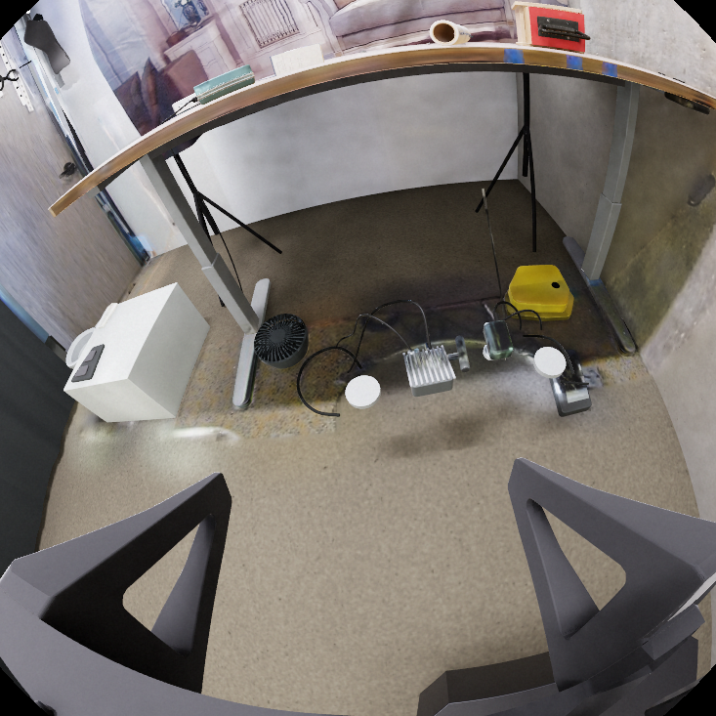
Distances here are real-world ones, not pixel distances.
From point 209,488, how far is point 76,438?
180.0cm

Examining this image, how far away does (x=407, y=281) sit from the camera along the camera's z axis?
1282 millimetres

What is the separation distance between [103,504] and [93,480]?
0.506ft

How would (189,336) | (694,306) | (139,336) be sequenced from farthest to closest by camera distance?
(189,336) > (139,336) > (694,306)

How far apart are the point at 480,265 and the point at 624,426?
2.754ft

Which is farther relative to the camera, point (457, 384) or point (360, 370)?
point (360, 370)

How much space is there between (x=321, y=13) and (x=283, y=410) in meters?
1.324

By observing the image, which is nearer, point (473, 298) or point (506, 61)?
point (506, 61)

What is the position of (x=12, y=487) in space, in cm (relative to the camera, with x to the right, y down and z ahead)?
(-157.3, 60.1, 79.8)

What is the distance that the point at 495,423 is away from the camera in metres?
0.870

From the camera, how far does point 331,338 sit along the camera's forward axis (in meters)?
1.190

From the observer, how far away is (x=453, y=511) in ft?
2.485

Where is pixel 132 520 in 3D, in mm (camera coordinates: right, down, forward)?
(-54, 39, 59)

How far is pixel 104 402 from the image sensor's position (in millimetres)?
1044

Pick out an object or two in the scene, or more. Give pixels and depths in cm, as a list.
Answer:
- long whitish cylinder (441, 34): 35.5 cm
- floor fan (292, 346): 113.4 cm
- red fronted wooden drawer (534, 29): 33.3 cm

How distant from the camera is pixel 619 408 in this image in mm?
780

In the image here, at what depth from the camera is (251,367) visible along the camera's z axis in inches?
45.27

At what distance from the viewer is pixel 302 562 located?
2.467 feet
